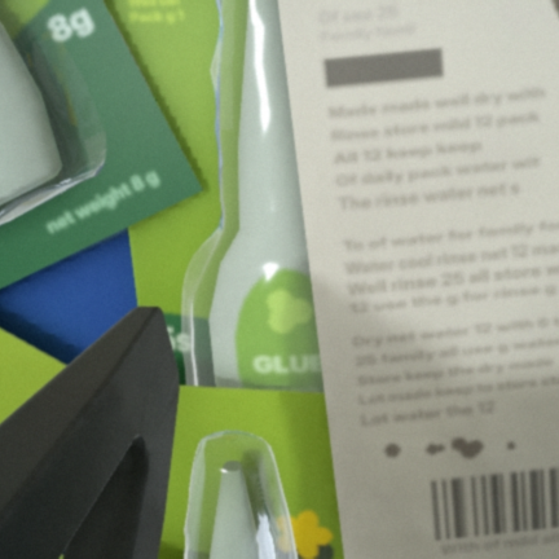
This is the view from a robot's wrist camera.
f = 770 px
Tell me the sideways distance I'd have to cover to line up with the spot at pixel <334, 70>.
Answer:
17 mm to the left.
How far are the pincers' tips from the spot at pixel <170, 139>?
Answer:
68 mm.
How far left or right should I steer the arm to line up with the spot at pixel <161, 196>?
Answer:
49 mm to the left.
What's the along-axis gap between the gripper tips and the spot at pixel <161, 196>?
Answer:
45 mm.
